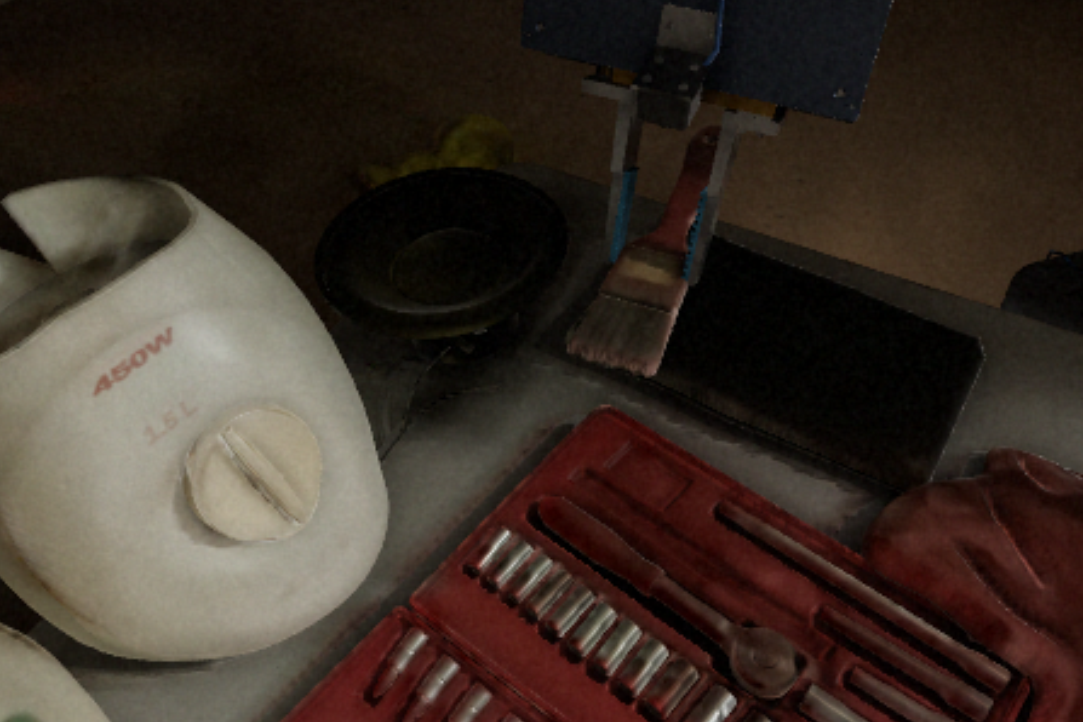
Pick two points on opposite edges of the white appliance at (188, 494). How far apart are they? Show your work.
Physical size ≈ 18.9 cm
Edge pixels: (34, 259), (283, 639)
Apparent size = √((283 - 34)² + (639 - 259)²) = 454 px
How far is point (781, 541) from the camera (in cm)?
38.4
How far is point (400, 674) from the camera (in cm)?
36.1
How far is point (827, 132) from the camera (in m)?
1.91
